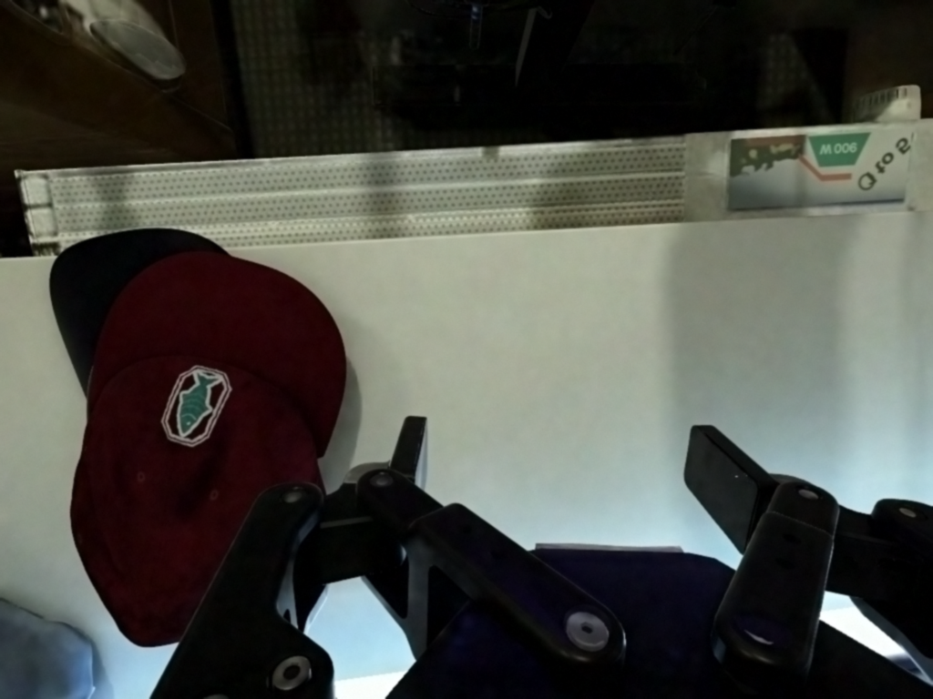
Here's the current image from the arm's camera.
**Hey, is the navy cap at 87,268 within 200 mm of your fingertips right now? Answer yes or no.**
No.

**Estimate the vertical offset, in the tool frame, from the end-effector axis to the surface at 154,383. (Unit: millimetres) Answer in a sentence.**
The gripper should go 37 mm down.

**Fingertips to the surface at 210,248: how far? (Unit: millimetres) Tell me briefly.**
Close to 322 mm.

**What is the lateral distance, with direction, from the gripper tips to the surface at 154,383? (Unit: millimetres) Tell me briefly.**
244 mm to the left, roughly.

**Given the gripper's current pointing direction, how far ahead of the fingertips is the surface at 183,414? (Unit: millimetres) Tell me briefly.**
Around 135 mm forward.

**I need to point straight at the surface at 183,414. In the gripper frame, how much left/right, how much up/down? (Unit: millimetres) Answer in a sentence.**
The gripper should go 219 mm to the left and 54 mm down.

